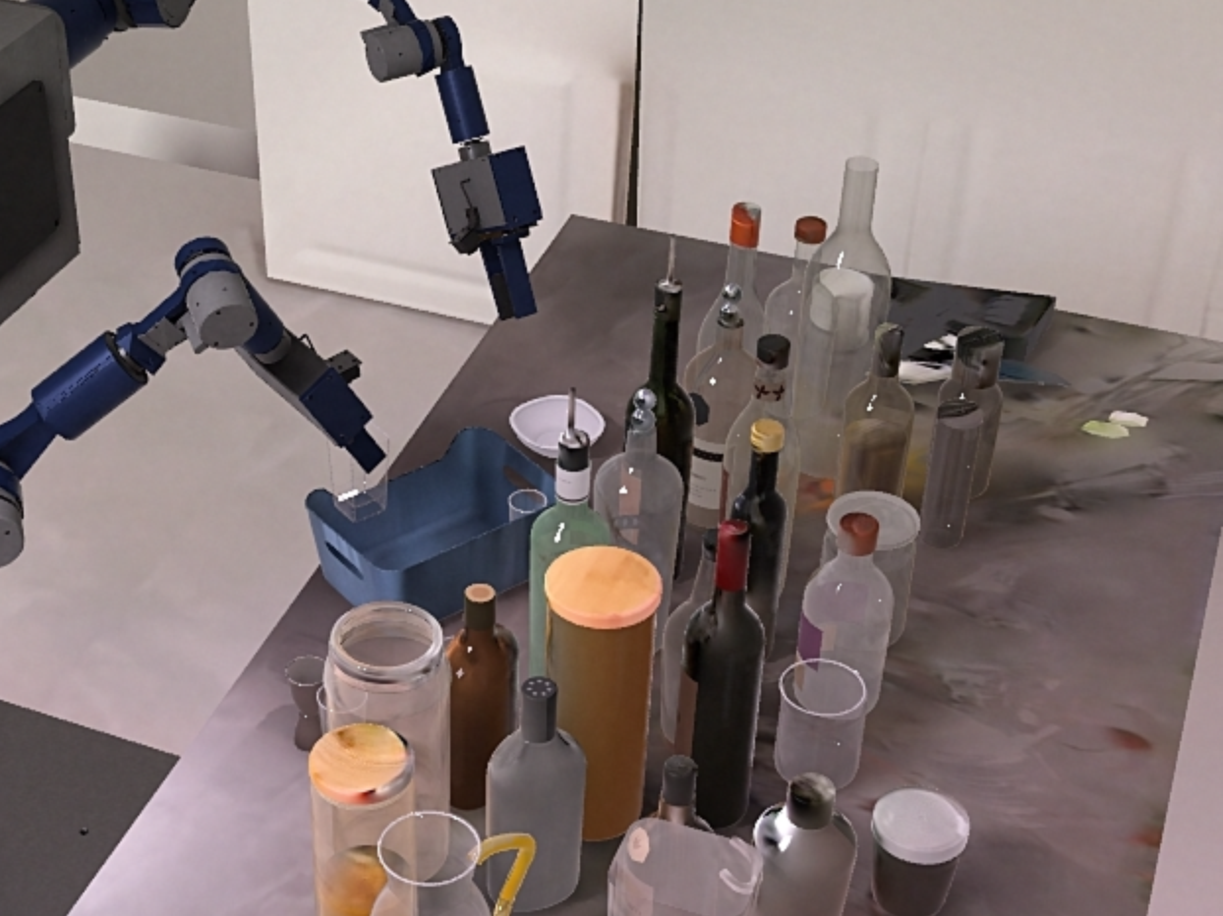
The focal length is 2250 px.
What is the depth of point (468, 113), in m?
2.483
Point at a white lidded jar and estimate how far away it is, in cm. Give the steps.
Position in the image: (901, 856)
Endpoints: (873, 853), (961, 853)
Size in pixels = 961 - 873 = 88 px
Real size ~ 7.6 cm
Distance = focal length * real size / size in pixels = 2250 * 7.6 / 88 = 194.3 cm
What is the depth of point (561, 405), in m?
2.577
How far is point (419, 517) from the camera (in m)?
2.414
